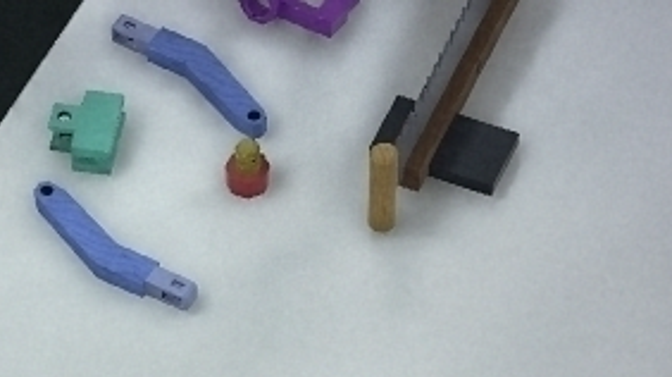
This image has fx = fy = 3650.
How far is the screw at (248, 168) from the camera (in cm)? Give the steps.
Actual size ≈ 3.8 cm
Opposite edges: (224, 181), (266, 160)
Size in pixels = sqrt((266 - 224)^2 + (181 - 160)^2) = 47 px
Distance = focal length * actual size / size in pixels = 3650 * 3.8 / 47 = 295.1 cm
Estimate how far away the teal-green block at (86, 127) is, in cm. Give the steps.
Actual size ≈ 6.8 cm
Opposite edges: (80, 171), (91, 91)
Size in pixels = sqrt((91 - 80)^2 + (171 - 91)^2) = 81 px
Distance = focal length * actual size / size in pixels = 3650 * 6.8 / 81 = 306.4 cm
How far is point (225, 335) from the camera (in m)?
2.848
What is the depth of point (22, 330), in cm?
285.8
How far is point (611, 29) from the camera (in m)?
3.027
